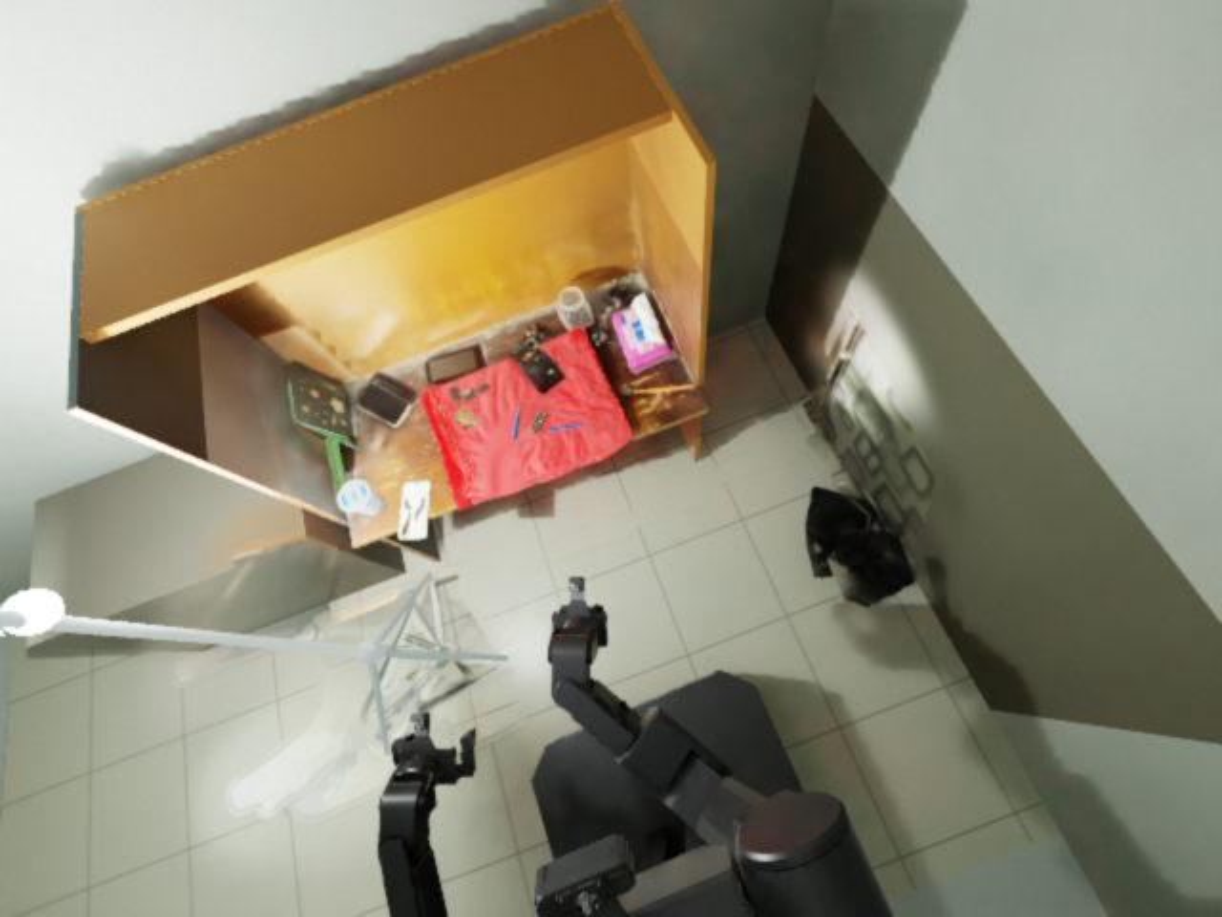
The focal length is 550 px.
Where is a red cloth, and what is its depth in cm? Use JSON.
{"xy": [468, 469], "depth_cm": 131.5}
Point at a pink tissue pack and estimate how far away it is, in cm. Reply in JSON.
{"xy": [646, 344], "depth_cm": 136.4}
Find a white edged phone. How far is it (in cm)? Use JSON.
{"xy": [379, 398], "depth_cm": 142.8}
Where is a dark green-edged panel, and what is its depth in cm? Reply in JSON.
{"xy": [327, 400], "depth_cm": 139.8}
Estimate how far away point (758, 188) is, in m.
1.434
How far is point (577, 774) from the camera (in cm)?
134.8
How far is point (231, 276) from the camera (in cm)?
79.5
